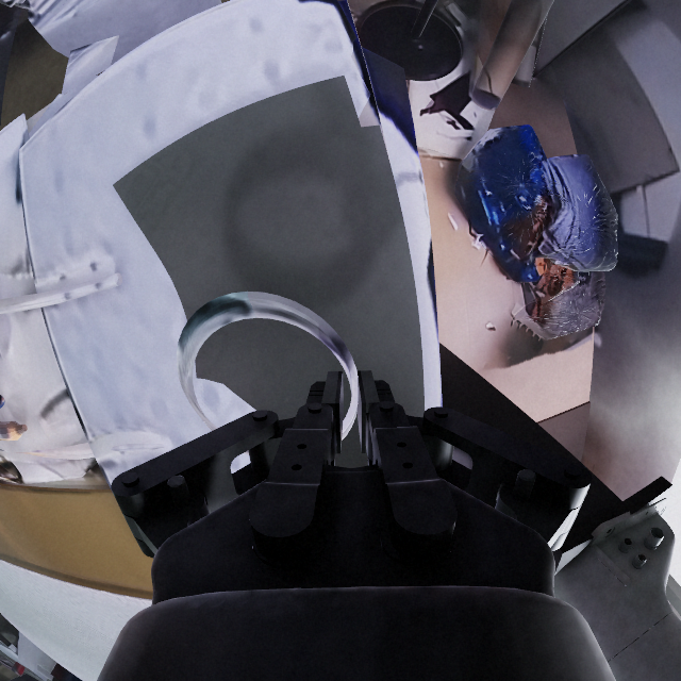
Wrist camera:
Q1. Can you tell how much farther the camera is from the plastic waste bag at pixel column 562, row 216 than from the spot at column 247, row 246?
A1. 624 mm.

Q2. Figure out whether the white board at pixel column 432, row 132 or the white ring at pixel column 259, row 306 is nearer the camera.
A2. The white ring.

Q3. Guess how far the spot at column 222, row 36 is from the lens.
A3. 151 mm.

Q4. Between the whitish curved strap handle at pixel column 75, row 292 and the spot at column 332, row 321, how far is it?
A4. 179 mm.

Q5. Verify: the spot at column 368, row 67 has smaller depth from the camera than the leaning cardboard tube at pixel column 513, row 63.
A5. Yes.

